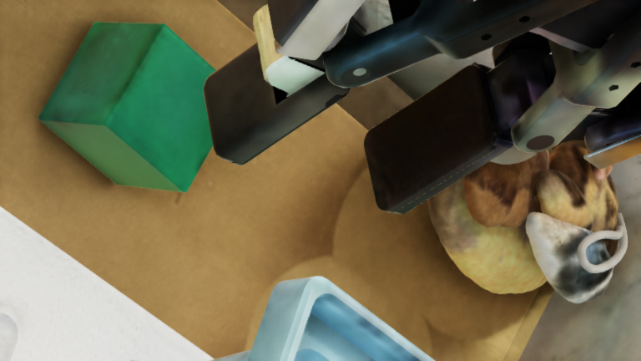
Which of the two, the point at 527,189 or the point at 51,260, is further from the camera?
My answer is the point at 527,189.

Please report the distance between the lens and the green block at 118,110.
It's roughly 61 cm from the lens.

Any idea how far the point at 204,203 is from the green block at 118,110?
Roughly 6 cm.

